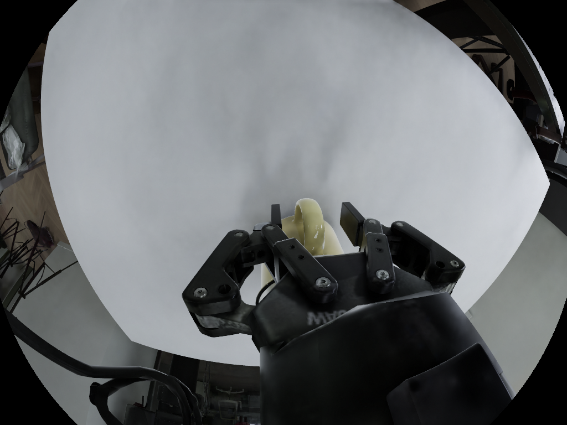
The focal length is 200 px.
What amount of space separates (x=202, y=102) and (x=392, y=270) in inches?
7.33

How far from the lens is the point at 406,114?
0.166 meters

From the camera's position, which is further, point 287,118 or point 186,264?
point 186,264

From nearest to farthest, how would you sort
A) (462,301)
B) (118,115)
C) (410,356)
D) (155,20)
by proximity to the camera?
(410,356), (155,20), (118,115), (462,301)

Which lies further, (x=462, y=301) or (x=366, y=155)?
(x=462, y=301)

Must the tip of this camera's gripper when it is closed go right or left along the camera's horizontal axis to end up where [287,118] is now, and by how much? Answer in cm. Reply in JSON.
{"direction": "left", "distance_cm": 1.9}

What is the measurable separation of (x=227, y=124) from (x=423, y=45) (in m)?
0.220

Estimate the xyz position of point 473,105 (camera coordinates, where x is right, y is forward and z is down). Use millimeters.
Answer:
(243, 153, -137)

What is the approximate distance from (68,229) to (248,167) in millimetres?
337

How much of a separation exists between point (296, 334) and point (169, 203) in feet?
0.655

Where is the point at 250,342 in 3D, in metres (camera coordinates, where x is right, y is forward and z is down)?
(-0.074, 0.385, 0.290)

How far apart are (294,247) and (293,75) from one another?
0.469 ft

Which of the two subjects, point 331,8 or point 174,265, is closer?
point 331,8

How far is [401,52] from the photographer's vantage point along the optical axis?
0.431 ft

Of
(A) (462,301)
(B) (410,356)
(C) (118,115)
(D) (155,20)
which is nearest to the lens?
(B) (410,356)

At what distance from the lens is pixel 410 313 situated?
0.113 feet

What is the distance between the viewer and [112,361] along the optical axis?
67.7 centimetres

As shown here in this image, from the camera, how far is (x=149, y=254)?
0.779ft

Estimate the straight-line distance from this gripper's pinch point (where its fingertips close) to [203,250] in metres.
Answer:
0.147

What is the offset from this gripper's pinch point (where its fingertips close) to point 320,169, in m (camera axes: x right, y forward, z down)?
(0.013, 0.022, -0.042)

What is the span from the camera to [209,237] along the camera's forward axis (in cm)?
22.8

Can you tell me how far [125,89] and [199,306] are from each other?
210 millimetres

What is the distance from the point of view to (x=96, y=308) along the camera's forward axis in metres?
0.825

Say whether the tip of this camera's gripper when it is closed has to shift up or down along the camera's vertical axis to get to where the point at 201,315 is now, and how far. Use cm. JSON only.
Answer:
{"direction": "down", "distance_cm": 4.2}

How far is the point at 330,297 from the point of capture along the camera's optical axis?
6.9 centimetres

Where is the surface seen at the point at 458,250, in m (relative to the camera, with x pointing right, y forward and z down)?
(0.338, 0.286, 0.073)

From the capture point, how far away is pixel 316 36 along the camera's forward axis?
128mm
